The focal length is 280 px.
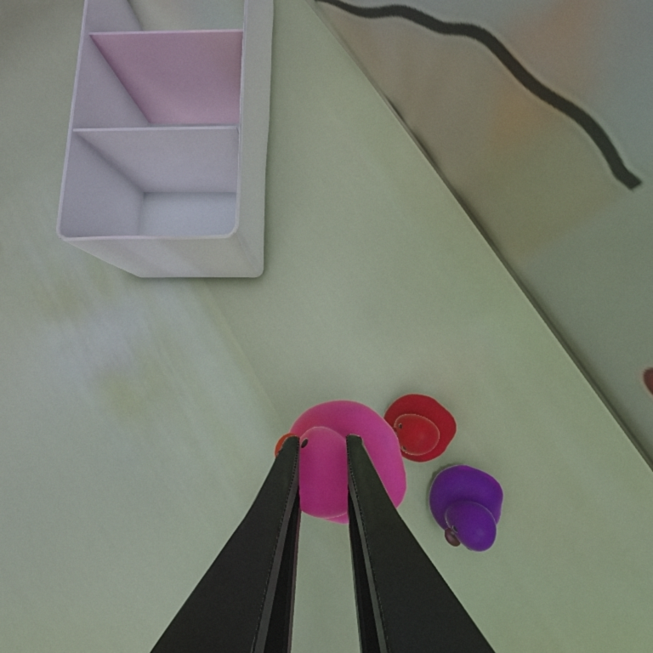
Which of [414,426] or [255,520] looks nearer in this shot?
[255,520]

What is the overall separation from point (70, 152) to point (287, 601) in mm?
257

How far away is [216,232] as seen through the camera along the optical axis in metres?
0.24

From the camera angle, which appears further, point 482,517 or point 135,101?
point 135,101

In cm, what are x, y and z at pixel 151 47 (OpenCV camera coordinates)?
(-12.2, -19.4, 19.6)

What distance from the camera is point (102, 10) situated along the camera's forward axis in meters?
0.20

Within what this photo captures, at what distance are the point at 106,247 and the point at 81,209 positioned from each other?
3.6cm

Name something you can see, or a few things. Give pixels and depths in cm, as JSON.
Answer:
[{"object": "purple rubber duck", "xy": [474, 518], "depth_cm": 17.7}, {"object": "white compartment storage box", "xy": [189, 162], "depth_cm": 20.8}, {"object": "red rubber duck", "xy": [423, 412], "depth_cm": 20.6}]

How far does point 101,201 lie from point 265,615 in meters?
0.26

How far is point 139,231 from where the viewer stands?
24.2 cm

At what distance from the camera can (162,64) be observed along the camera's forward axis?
0.677 ft

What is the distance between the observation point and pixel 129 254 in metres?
0.19

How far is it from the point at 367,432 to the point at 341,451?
0.02 metres

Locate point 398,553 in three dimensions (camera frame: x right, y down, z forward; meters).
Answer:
(0.014, 0.044, 0.054)

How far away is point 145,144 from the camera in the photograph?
0.622 feet

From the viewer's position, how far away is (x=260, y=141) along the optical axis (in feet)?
0.74

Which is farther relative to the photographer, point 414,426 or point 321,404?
point 414,426

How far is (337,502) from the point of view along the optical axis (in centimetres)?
8.5
